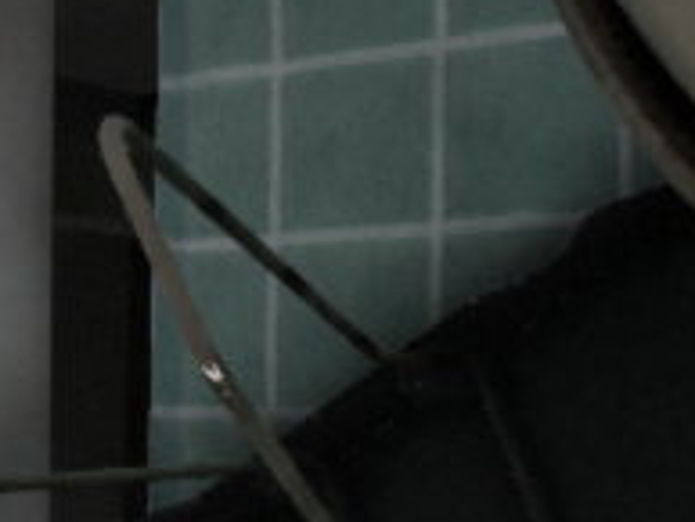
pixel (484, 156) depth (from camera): 393 millimetres
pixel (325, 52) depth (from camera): 426 millimetres
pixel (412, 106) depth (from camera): 407 millimetres
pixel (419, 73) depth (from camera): 407 millimetres
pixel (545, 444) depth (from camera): 372 millimetres
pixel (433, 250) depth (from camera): 399 millimetres
